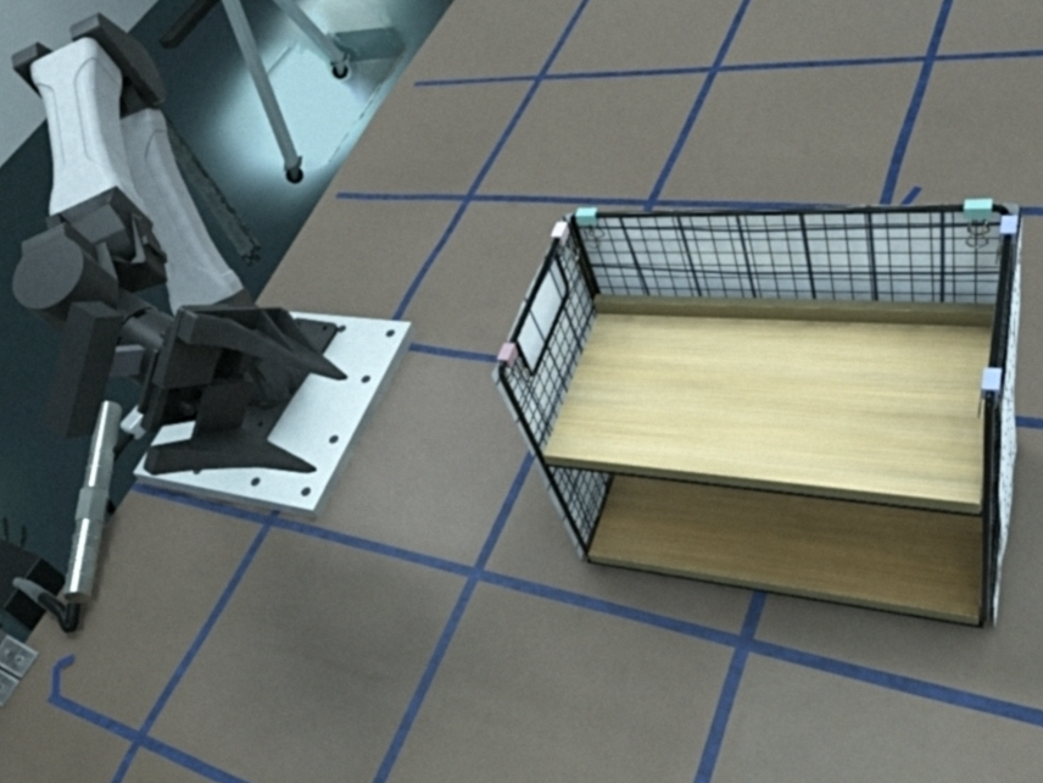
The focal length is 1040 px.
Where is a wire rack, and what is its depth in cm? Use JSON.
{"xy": [760, 471], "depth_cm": 69.7}
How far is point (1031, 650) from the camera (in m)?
0.71
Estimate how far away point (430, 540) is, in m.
0.96
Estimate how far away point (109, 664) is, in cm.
100.9
